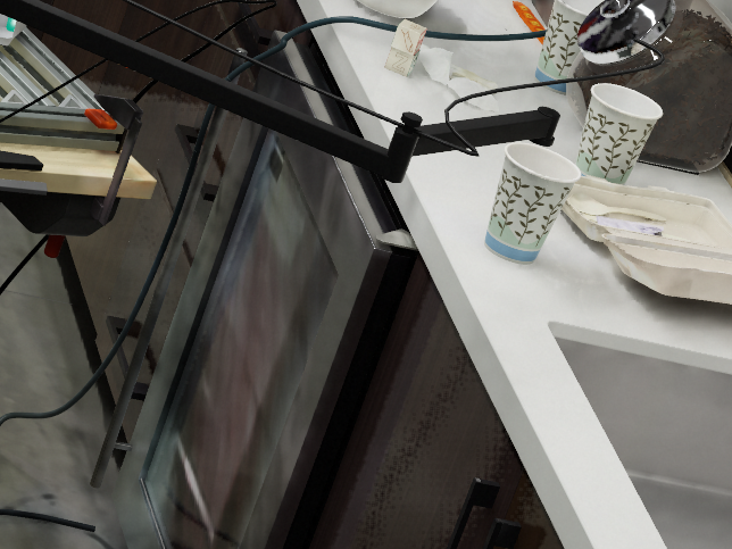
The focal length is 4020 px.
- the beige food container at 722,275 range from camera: 15 feet
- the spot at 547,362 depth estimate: 14 feet
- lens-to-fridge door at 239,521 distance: 16 feet
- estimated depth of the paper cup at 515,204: 15 feet
